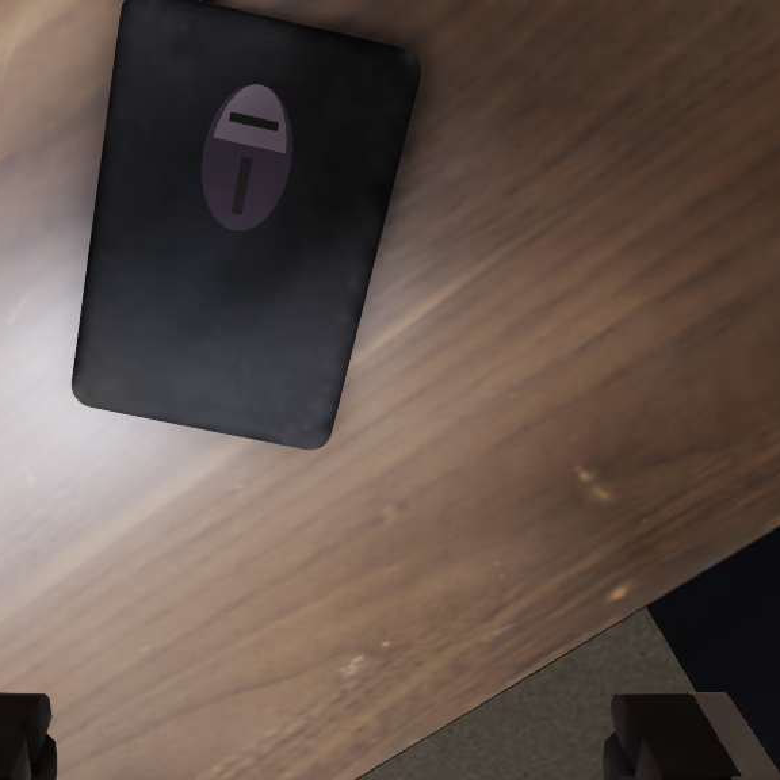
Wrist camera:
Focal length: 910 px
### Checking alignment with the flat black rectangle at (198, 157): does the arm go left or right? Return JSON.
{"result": "left"}

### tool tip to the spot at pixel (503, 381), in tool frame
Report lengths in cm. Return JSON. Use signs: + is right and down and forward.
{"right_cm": 4.8, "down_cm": -0.9, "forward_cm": 11.2}

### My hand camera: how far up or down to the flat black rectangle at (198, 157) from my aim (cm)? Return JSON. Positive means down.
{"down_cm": -6.5}

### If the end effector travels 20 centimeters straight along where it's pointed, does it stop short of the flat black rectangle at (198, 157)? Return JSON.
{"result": false}

